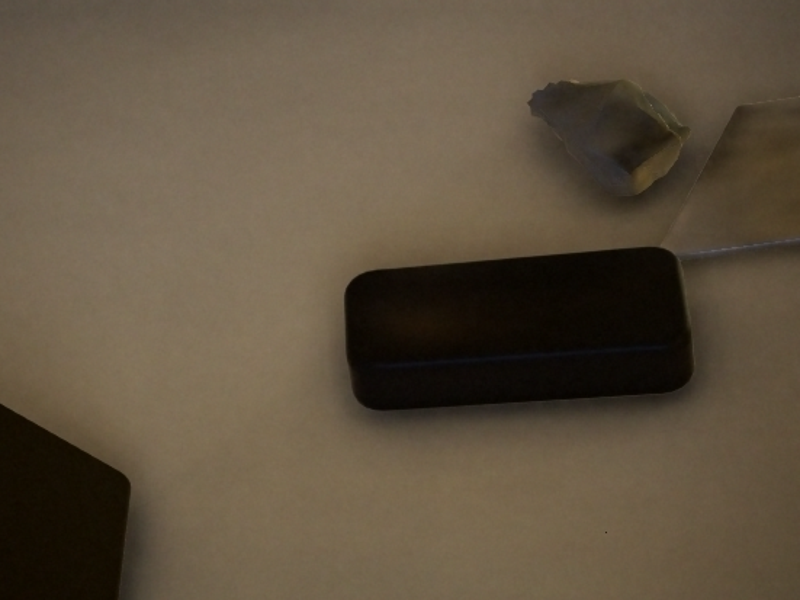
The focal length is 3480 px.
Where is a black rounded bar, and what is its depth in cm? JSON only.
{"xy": [627, 334], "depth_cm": 80.8}
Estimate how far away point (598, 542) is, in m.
0.780
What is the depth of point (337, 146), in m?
0.909
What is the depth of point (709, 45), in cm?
92.1
